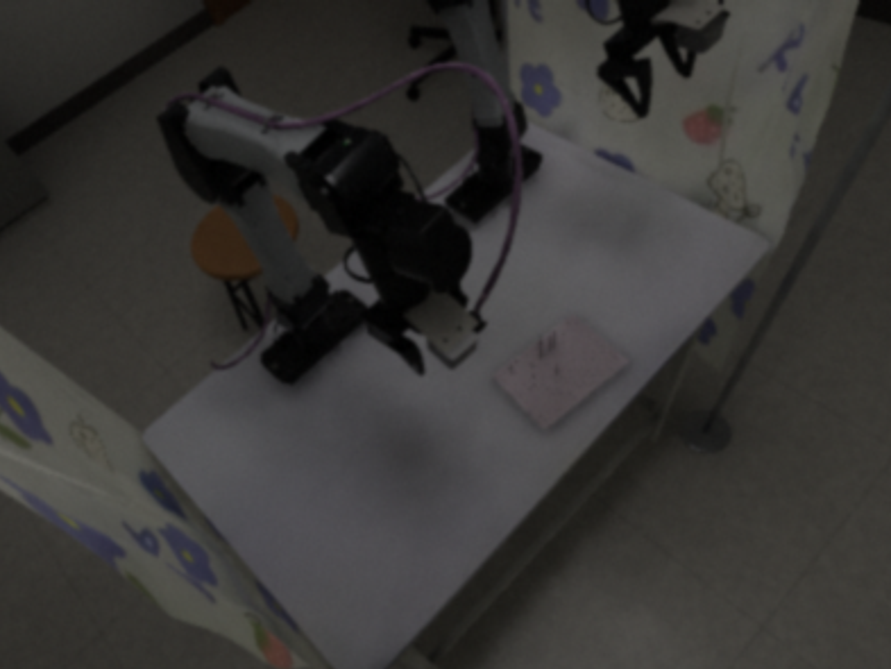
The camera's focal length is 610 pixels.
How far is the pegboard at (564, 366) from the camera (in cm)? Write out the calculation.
Physical span ~ 17.8 cm
Opposite edges: (517, 404), (600, 338)
Span in pixels = sqrt((600 - 517)**2 + (404 - 338)**2) = 106 px
Depth = focal length * physical span / span in pixels = 610 * 17.8 / 106 = 102.4 cm
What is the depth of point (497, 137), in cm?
102.5
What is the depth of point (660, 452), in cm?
165.5
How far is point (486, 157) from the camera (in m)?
1.066
